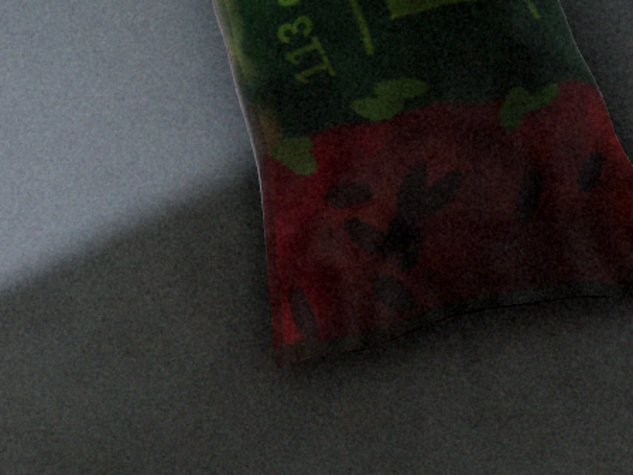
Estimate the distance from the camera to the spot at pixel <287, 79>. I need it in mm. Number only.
326
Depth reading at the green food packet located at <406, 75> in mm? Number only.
325
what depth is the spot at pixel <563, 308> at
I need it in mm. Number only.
329
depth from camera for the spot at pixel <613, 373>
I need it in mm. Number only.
323
